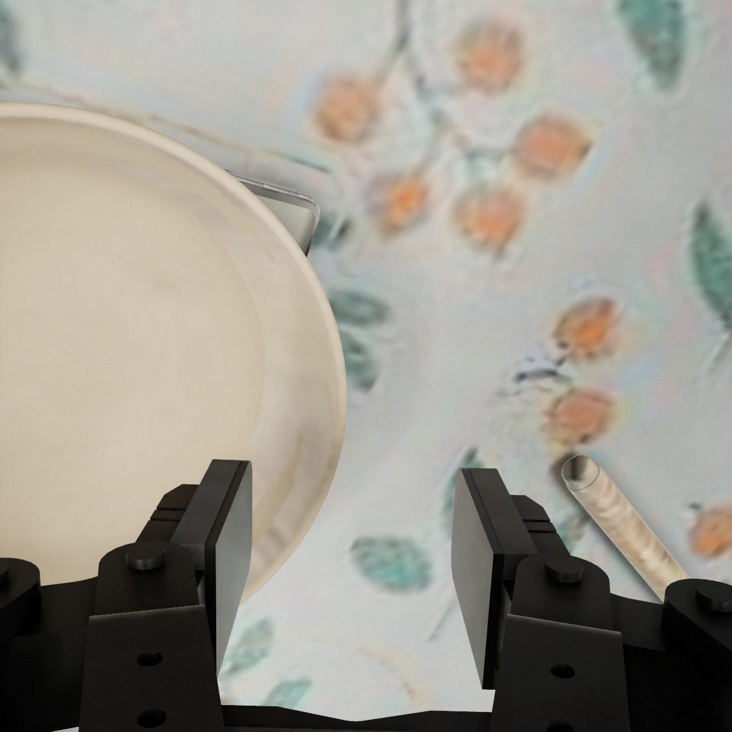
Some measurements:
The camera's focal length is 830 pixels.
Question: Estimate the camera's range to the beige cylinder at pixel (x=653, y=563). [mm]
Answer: Around 285 mm

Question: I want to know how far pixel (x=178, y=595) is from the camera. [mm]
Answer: Around 102 mm

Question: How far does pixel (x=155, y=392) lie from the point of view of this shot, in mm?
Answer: Around 215 mm

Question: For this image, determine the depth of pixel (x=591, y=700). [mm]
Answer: Around 77 mm

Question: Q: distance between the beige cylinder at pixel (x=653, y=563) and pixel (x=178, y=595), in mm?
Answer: Around 223 mm

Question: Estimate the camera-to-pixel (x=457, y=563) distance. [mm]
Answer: Around 151 mm

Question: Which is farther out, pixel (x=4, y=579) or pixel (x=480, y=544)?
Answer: Pixel (x=480, y=544)

